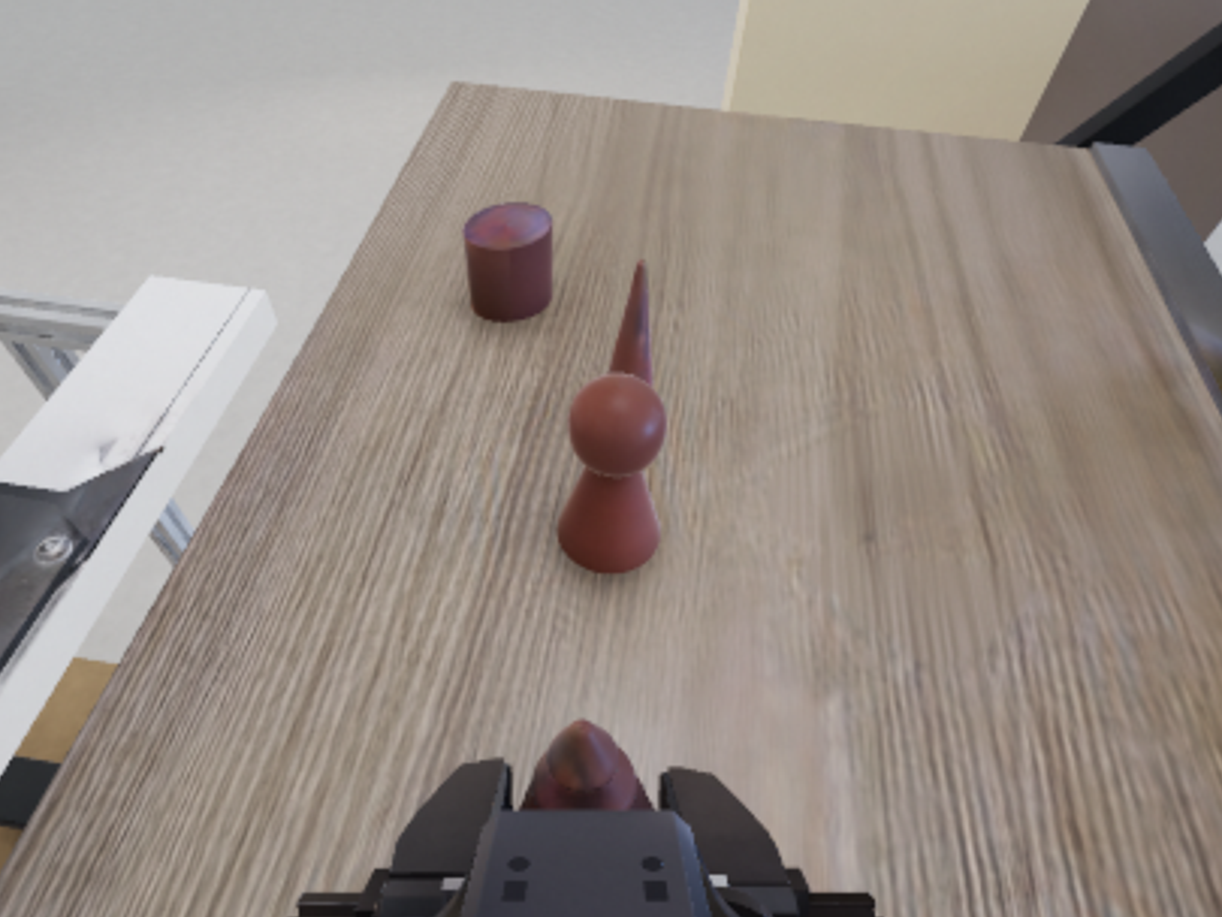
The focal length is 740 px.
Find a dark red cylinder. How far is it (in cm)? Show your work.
Position in the image: (520, 251)
Edges: (506, 202), (506, 322)
Apparent size = 322 - 202 = 120 px
True size ≈ 5.2 cm
Depth = focal length · true size / apparent size = 740 · 5.2 / 120 = 32.1 cm
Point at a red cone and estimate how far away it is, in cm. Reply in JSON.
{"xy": [629, 348], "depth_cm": 27.2}
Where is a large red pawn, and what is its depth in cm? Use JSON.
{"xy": [595, 520], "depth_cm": 25.1}
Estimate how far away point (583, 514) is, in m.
0.25
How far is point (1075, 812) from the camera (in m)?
0.22
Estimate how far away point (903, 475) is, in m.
0.30
